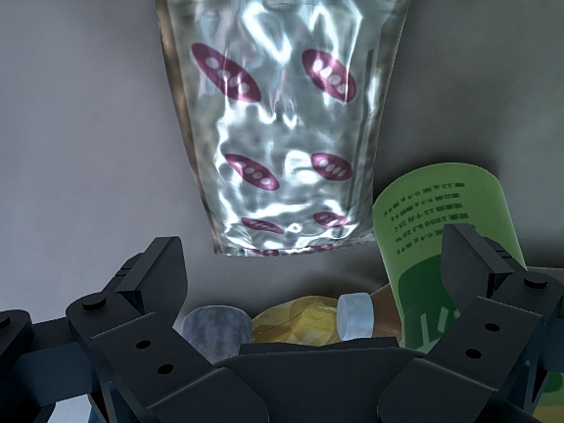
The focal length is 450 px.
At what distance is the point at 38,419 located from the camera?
10.1 cm

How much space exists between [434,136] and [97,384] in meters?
0.163

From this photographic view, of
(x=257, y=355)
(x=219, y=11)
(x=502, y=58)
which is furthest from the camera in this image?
(x=502, y=58)

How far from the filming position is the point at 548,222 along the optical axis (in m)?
0.252

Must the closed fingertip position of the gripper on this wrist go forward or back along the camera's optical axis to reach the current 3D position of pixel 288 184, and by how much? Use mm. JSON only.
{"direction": "forward", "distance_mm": 25}

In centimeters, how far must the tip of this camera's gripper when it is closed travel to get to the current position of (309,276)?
14.5

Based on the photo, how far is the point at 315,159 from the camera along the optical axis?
168 mm

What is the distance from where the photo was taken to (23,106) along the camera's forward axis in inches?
7.28

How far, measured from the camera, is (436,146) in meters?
0.204

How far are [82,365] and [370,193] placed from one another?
13.7cm

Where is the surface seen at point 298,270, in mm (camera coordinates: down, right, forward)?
(38, 11, 289)

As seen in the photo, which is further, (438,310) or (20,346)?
(438,310)

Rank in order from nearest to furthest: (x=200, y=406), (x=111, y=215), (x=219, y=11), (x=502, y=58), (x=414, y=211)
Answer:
(x=200, y=406), (x=219, y=11), (x=502, y=58), (x=414, y=211), (x=111, y=215)

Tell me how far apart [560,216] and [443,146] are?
103 millimetres

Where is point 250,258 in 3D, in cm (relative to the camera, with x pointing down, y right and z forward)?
(2.9, -1.9, 27.7)

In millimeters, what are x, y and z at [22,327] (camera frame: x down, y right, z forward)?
(24, -54, 98)

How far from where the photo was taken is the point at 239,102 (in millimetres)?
152

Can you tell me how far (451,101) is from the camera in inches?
7.22

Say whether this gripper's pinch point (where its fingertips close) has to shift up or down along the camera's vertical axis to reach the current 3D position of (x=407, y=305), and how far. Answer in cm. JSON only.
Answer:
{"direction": "down", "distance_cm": 2.7}

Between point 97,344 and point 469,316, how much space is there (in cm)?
6.7

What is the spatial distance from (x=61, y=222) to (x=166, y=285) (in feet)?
0.464

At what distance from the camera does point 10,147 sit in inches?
7.96

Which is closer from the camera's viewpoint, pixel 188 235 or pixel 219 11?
pixel 219 11

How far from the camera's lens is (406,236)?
7.65 inches

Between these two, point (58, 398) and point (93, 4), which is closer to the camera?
point (58, 398)

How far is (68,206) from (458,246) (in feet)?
0.631

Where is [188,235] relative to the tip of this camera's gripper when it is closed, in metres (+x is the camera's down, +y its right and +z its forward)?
(0.001, -0.063, 0.103)
